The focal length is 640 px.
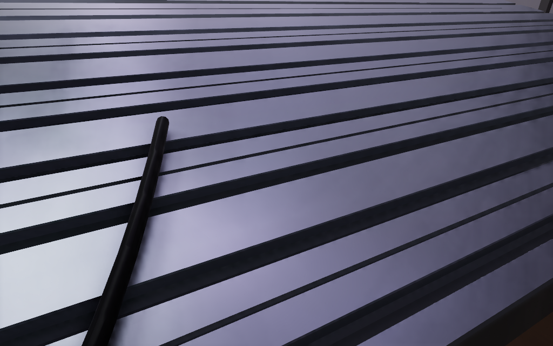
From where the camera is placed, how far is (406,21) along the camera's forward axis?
2.152 feet

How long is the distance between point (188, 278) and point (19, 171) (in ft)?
0.275

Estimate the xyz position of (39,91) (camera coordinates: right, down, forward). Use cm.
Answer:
(-11.4, -3.9, 30.6)

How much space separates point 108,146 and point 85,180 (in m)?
0.033

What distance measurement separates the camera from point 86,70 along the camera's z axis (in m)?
0.347

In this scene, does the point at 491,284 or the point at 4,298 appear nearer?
the point at 4,298

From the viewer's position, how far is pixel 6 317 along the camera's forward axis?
0.162 meters

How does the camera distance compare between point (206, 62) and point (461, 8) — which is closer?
point (206, 62)

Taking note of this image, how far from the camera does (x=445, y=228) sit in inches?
9.80

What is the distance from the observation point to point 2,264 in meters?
0.181

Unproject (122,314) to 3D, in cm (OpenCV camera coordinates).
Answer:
(-4.4, 4.1, 18.4)

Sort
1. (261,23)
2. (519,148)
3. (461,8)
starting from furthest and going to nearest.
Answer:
(461,8), (261,23), (519,148)

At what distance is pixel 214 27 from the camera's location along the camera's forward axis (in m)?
0.490

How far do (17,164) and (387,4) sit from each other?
0.584 meters

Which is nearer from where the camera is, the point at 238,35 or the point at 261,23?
the point at 238,35

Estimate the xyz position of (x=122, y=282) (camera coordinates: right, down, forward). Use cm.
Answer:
(-4.2, 3.0, 17.4)

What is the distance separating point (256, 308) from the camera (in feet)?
0.603

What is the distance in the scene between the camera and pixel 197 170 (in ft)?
0.846

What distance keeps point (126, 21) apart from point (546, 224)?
0.316 m

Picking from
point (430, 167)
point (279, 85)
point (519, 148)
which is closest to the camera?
point (430, 167)

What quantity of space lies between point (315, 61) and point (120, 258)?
296 mm

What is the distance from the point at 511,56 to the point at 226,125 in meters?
0.375

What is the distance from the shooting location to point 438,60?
0.518m
